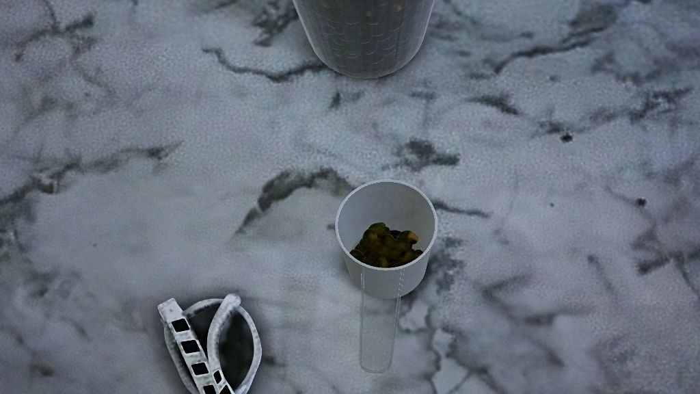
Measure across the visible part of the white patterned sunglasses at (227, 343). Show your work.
Real size ~ 4.4 cm
Endpoints: (168, 349), (260, 341)
Size in the image = sqrt((260 - 168)**2 + (349 - 341)**2) = 92 px
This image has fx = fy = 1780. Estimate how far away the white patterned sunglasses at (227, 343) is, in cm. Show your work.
Depth = focal length * real size / size in the image = 1780 * 4.4 / 92 = 85.1 cm
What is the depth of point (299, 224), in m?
0.88
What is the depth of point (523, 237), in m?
0.87
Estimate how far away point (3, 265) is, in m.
0.88
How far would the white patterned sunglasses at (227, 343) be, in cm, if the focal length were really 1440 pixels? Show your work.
Depth = focal length * real size / size in the image = 1440 * 4.4 / 92 = 68.9 cm
